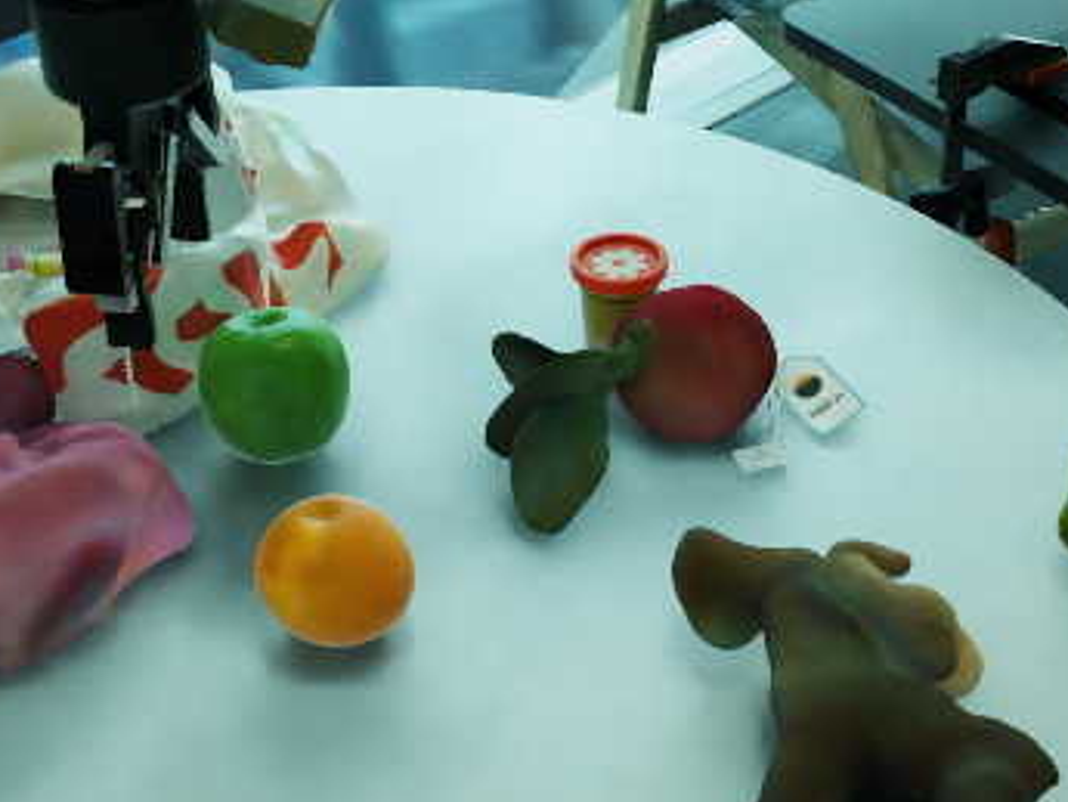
### Any idea how far the red radish at (555, 444) is from the brown plush toy at (868, 685)?
218 millimetres

### Edge to edge, how wide is the green apple?
77 millimetres

### What's the orange fruit's width?
70 millimetres

### Please tell me whether the brown plush toy or the green apple is farther from the camera.
the green apple

